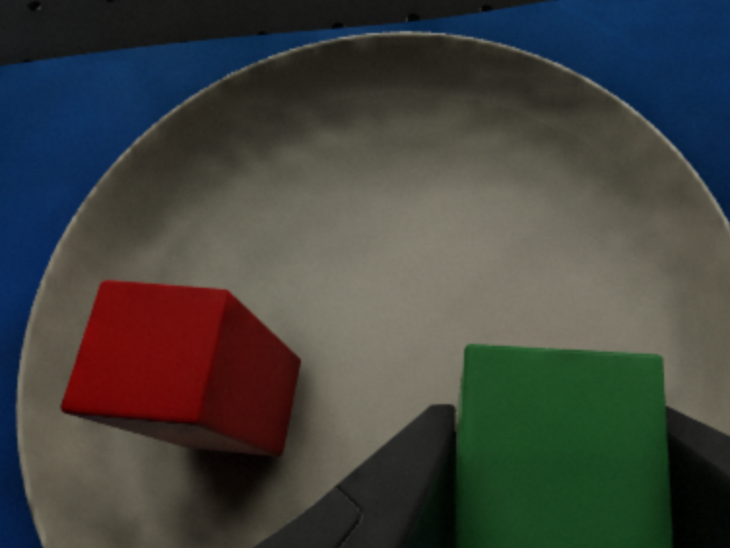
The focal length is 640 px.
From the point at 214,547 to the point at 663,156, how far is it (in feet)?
0.56

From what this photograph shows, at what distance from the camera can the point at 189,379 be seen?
13.8cm

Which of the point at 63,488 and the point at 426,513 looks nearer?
the point at 426,513

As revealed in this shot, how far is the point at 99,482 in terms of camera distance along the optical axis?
0.610ft

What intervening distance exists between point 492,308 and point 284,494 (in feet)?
0.26

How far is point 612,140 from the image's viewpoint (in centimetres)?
19.8

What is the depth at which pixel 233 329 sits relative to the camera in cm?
14.9

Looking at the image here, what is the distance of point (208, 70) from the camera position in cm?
25.0

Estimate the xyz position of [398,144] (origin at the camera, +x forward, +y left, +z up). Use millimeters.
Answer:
(222, -13, 44)

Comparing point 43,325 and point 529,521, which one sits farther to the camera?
point 43,325

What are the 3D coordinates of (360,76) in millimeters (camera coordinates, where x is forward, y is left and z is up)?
(220, 0, 67)

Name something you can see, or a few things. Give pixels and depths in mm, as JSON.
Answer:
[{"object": "green block", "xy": [593, 465], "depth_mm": 82}, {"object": "red block", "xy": [218, 399], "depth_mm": 144}]

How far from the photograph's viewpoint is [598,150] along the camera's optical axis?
0.20m

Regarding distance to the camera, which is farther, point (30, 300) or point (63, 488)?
point (30, 300)

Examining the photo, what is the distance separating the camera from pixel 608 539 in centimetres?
7.9

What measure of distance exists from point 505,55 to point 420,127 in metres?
0.04

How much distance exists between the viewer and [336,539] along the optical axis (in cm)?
6.1

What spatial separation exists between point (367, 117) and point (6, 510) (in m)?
0.16
